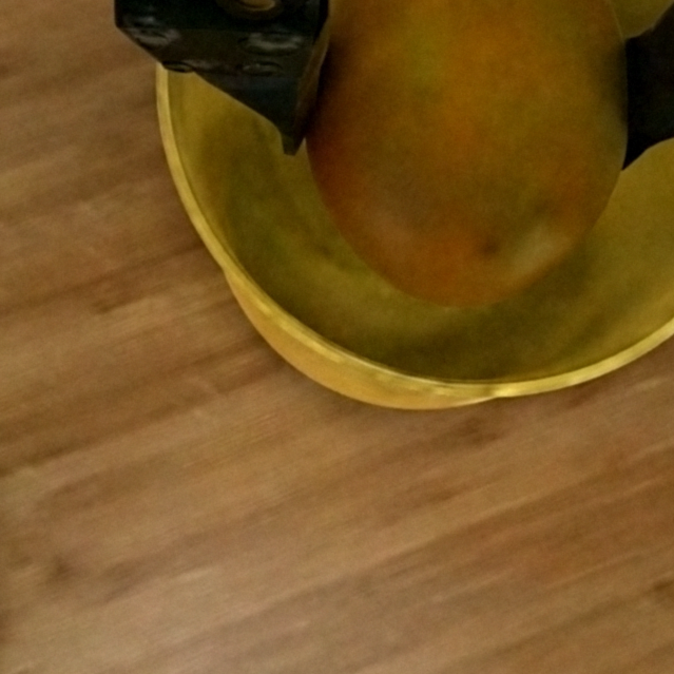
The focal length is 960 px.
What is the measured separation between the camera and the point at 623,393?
243 millimetres

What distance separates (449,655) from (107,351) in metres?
0.112

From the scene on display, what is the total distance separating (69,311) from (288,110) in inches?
4.37

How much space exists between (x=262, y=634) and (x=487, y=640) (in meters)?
0.055

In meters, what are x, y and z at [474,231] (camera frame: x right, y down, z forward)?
(0.022, -0.017, 0.157)

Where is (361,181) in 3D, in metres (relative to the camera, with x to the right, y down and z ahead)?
(0.004, -0.026, 0.161)

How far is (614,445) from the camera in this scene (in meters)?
0.241

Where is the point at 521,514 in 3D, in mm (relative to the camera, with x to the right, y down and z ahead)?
(46, 44, 236)

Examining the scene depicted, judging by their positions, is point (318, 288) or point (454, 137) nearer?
point (454, 137)

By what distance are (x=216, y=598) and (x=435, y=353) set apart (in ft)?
0.261

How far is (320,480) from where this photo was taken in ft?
0.770

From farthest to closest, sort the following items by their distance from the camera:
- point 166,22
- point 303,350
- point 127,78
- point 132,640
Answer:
point 127,78 → point 132,640 → point 303,350 → point 166,22

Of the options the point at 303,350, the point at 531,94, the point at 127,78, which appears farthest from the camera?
the point at 127,78

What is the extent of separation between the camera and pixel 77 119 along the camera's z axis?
0.245 meters

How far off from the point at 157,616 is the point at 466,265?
0.121m

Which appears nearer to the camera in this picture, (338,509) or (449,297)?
(449,297)

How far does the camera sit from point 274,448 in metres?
0.235

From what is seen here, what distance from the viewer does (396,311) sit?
239 millimetres

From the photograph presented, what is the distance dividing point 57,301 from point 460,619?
126 millimetres

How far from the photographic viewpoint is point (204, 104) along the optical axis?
0.624 feet

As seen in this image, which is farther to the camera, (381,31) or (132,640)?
(132,640)

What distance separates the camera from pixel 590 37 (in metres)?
0.158

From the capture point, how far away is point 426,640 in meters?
0.230
